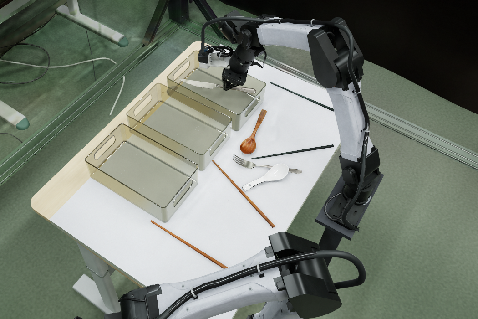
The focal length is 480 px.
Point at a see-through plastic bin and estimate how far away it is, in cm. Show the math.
Location: (129, 164)
Edges: (100, 143), (187, 197)
Span in pixels = √((187 - 100)² + (197 - 143)²) = 102 px
Actual span ≈ 27.3 cm
Depth = focal length · actual span / span in pixels = 480 · 27.3 / 102 = 128.5 cm
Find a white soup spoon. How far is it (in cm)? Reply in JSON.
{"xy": [271, 174], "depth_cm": 126.8}
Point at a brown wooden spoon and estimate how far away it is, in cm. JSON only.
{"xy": [251, 145], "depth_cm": 133.3}
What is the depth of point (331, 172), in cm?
203.4
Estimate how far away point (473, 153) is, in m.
2.065
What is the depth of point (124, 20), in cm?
267.4
